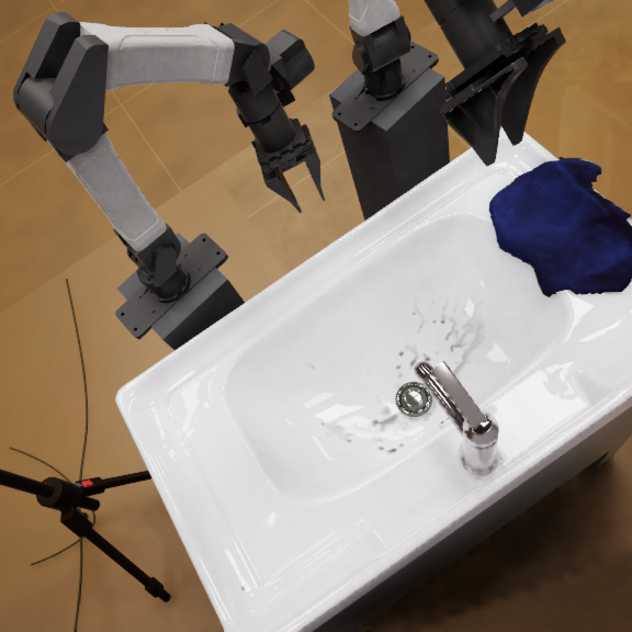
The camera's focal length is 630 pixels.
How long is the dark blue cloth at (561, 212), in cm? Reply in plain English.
Roughly 21.7 centimeters.

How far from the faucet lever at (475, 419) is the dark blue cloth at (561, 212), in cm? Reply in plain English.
40.6 centimeters or so.

